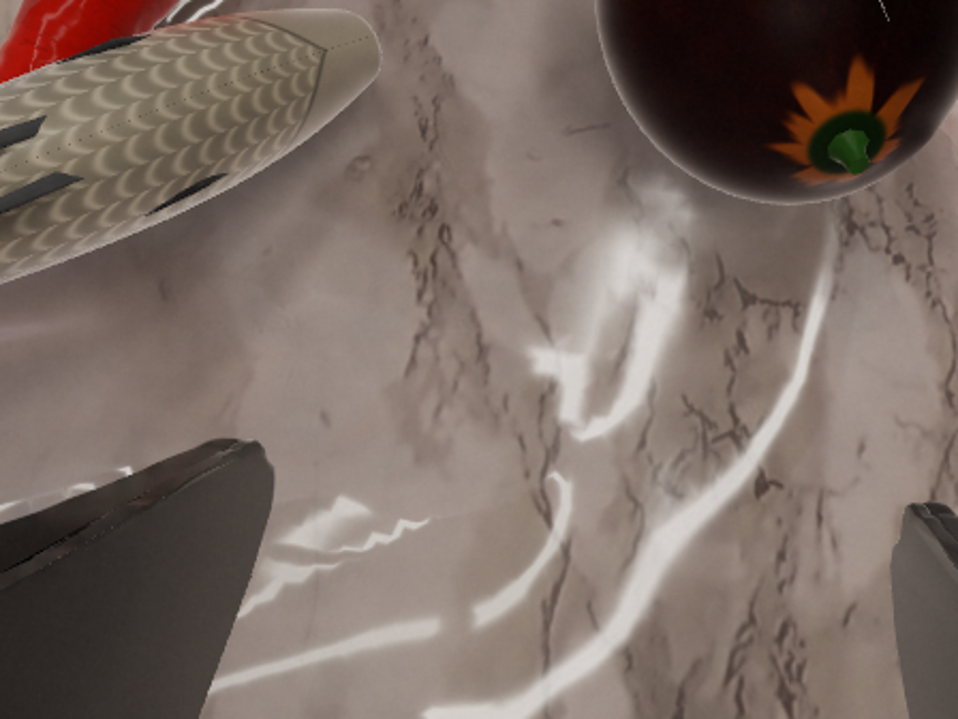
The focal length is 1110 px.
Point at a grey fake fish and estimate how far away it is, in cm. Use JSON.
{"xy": [146, 131], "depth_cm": 18.4}
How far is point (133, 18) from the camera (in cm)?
24.5
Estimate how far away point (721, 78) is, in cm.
19.4
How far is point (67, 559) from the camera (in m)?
0.10
